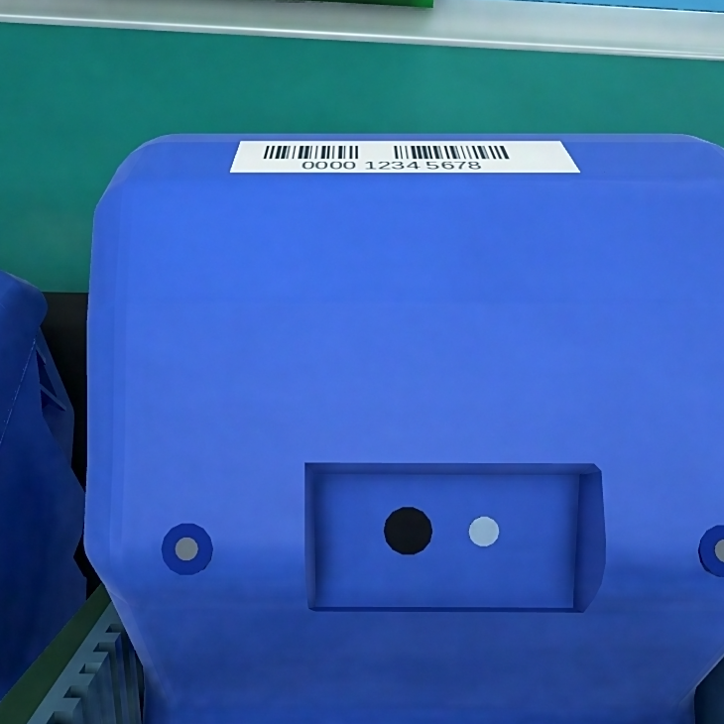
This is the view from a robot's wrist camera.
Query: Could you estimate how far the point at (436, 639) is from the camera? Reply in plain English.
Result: That's 2.5 inches.
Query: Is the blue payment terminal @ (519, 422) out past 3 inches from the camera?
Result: no
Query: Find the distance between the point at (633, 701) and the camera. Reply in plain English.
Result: I'd say 3.0 inches.
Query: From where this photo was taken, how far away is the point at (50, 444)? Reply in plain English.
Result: 4.0 inches from the camera.
